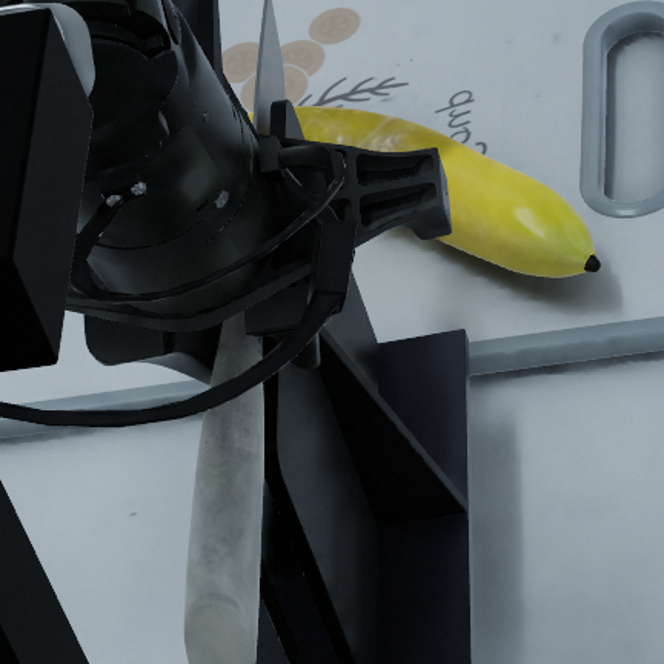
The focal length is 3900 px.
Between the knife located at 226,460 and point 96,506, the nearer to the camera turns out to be the knife located at 226,460.
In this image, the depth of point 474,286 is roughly 1.34 meters.
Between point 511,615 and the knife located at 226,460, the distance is 0.21 meters.
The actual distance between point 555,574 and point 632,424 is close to 0.07 meters.
